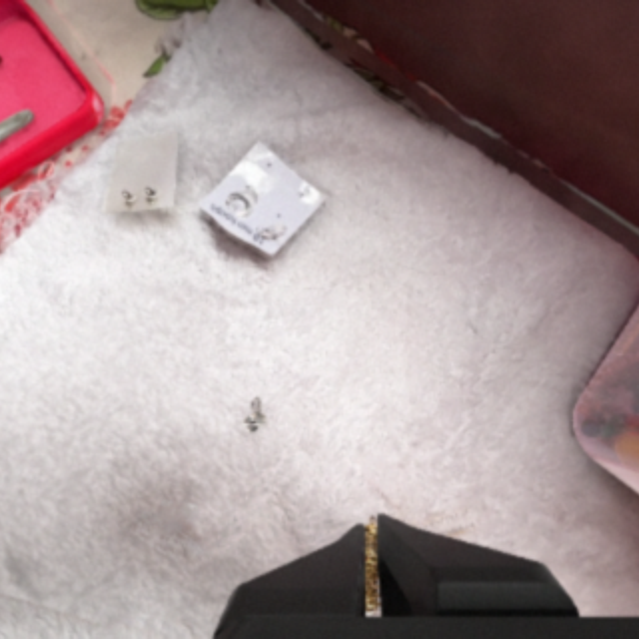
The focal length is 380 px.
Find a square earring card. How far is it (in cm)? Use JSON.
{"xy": [272, 194], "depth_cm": 16.8}
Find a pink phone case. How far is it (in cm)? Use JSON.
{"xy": [14, 84], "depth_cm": 18.0}
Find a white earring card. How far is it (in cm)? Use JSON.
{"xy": [144, 174], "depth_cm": 16.5}
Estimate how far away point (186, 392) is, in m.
0.16
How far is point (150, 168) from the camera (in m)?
0.17
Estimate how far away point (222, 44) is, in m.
0.18
